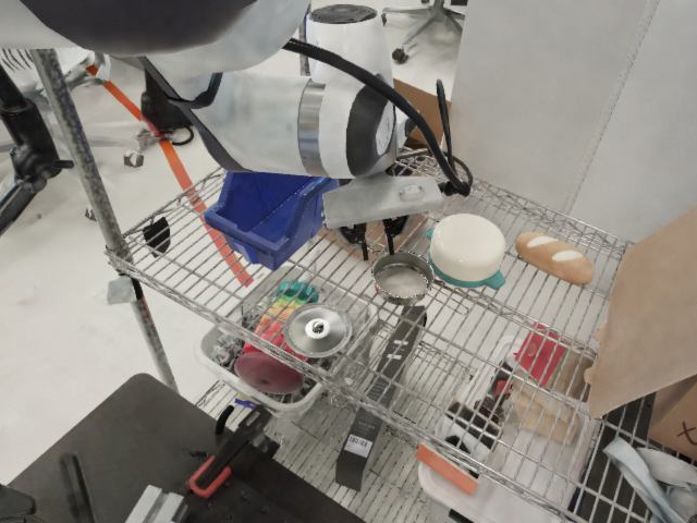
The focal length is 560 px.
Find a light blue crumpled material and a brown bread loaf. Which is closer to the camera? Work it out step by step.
Light blue crumpled material: at (695, 497), depth ≈ 70.4 cm
Brown bread loaf: at (547, 250), depth ≈ 91.8 cm
Compare the depths: 70.4 < 91.8
Answer: light blue crumpled material
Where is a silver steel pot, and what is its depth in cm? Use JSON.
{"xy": [410, 286], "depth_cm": 89.2}
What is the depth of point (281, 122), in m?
0.510
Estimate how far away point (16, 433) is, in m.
1.366
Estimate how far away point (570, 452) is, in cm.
118.5
